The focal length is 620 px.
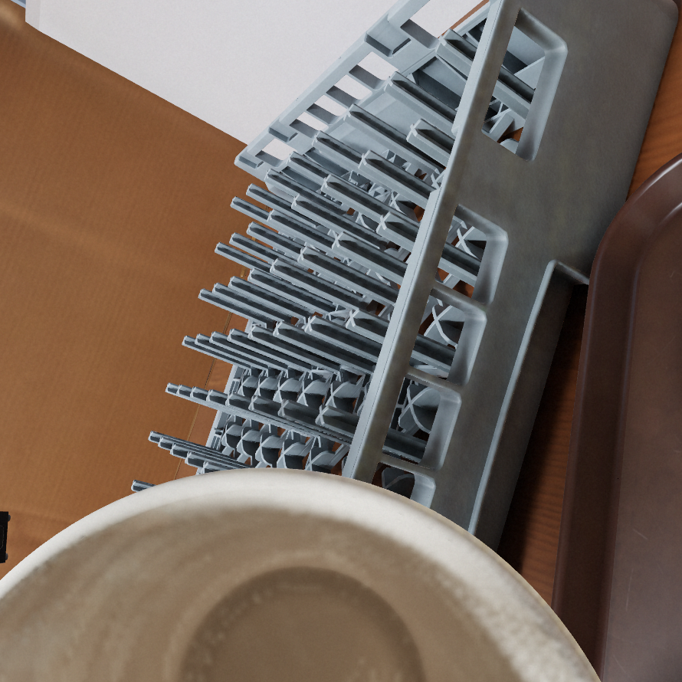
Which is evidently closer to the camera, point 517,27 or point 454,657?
point 454,657

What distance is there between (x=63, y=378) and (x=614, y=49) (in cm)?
70.3

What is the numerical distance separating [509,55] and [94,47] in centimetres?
58.7

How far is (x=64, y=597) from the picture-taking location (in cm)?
7.0

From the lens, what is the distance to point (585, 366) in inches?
10.83

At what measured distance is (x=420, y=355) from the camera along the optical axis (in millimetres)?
331

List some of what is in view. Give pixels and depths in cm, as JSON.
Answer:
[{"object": "grey dishwasher rack", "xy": [473, 78], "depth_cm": 28.6}]

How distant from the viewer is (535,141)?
299mm

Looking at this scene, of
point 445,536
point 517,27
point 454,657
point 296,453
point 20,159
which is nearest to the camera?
point 445,536

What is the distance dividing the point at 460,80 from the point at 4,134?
589mm

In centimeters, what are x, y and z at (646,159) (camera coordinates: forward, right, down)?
(32.0, 15.2, -8.9)

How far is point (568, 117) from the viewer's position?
0.305 m

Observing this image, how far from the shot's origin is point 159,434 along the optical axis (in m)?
0.625

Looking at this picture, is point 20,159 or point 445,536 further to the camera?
point 20,159

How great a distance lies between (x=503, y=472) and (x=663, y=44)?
0.767 ft

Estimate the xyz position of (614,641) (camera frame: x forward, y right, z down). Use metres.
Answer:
(0.228, 0.105, 0.115)

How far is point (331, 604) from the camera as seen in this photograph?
13.6 cm

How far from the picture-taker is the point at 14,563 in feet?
2.447
